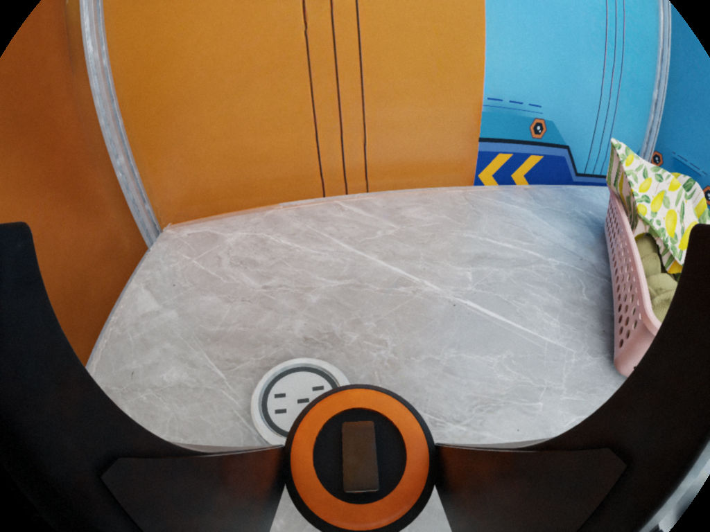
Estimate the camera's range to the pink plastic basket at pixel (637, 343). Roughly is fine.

0.14 meters.

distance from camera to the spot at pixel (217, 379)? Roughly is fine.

0.21 meters.

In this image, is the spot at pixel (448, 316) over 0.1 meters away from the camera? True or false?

True.

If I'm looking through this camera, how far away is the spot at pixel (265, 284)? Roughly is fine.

0.30 meters.

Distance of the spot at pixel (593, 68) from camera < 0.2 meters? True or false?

False.

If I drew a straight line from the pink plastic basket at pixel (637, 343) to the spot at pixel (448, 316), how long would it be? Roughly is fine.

0.18 meters.

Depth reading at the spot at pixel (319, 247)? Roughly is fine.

0.34 meters.

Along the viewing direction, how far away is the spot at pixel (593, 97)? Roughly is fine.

0.37 meters.

